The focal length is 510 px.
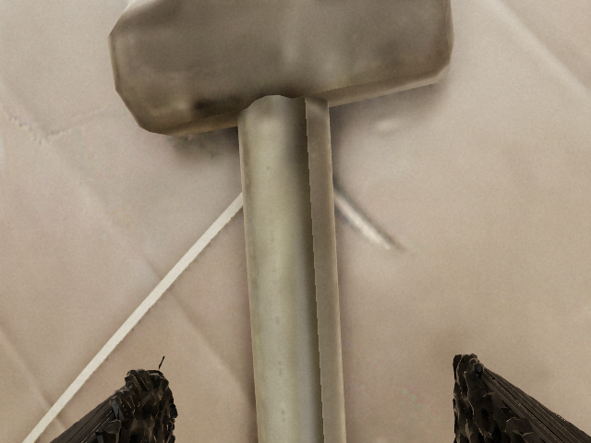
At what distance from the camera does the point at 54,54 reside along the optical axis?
0.203 meters

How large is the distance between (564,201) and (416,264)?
0.157ft

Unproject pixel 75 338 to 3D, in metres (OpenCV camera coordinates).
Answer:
(-0.091, 0.048, 0.209)

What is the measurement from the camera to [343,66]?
13.4 cm

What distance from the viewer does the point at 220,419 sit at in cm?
19.2

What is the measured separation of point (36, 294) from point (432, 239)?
163 millimetres

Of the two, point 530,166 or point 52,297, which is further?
point 52,297

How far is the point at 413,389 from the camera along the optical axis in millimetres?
170

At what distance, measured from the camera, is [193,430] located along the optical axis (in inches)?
7.72

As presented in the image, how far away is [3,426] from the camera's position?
224mm

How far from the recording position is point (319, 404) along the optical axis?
0.491 feet

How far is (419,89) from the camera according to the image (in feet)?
0.536

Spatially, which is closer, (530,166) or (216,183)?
(530,166)

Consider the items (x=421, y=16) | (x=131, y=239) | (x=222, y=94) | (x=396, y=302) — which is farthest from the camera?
(x=131, y=239)

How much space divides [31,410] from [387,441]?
0.498ft

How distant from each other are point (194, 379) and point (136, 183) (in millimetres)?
79

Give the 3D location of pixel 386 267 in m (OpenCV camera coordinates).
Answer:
(0.030, 0.015, 0.170)
